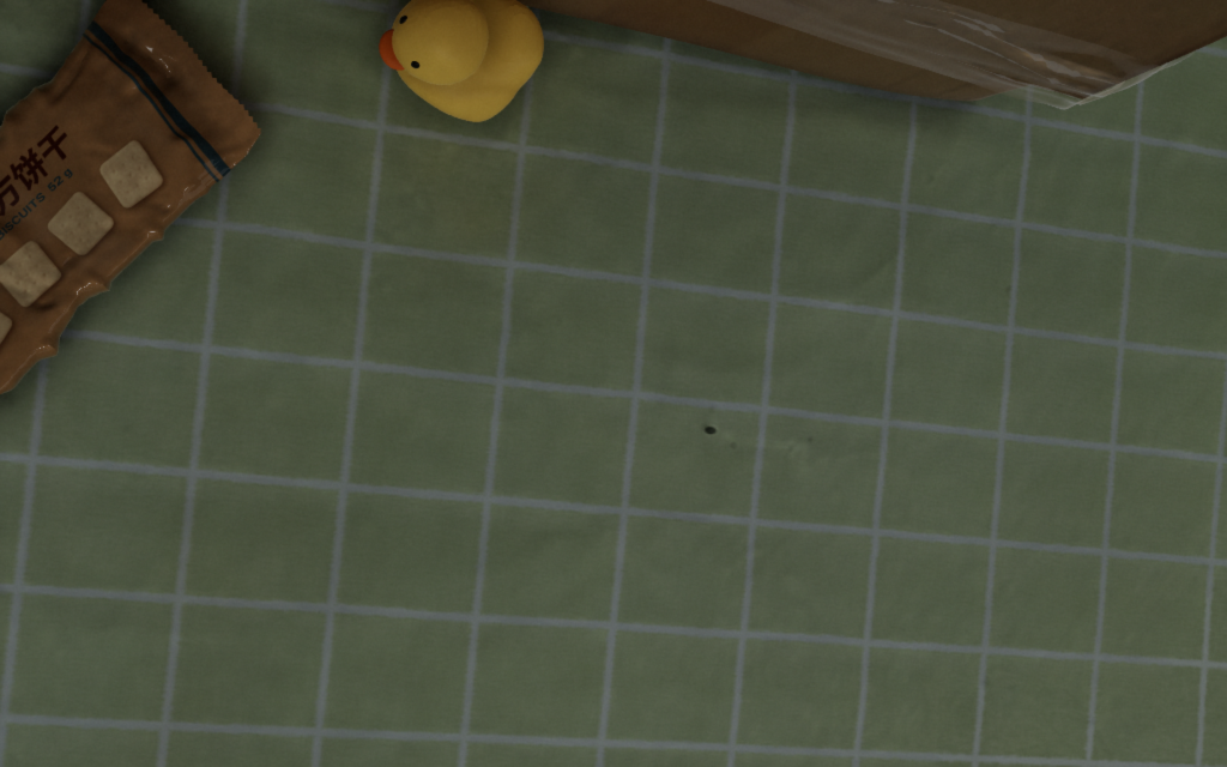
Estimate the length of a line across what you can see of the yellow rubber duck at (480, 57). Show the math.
True span ≈ 4.6 cm
Endpoints: (408, 3), (520, 87)
Span in pixels = √((520 - 408)² + (87 - 3)²) = 140 px
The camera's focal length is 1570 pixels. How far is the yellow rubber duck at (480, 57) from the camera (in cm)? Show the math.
Distance = focal length × true span / span in pixels = 1570 × 4.6 / 140 = 51.6 cm
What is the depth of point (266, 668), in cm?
50.2
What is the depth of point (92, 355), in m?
0.488
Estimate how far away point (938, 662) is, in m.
0.572
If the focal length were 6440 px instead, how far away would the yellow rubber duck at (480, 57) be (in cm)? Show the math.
Distance = focal length × true span / span in pixels = 6440 × 4.6 / 140 = 211.6 cm
